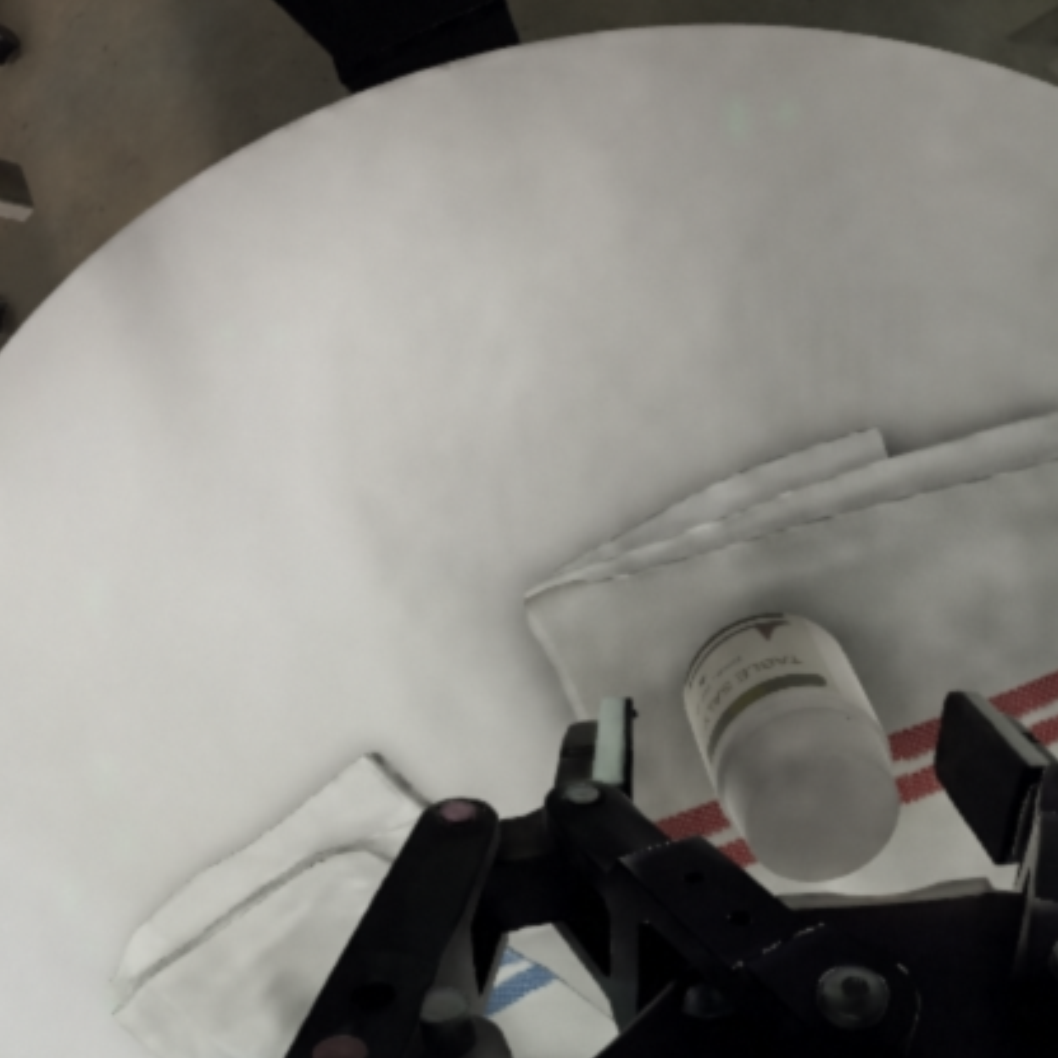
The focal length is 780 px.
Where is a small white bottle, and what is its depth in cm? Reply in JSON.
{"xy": [769, 682], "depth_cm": 15.6}
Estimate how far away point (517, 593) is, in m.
0.20
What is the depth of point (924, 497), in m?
0.18
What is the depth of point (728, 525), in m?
0.19
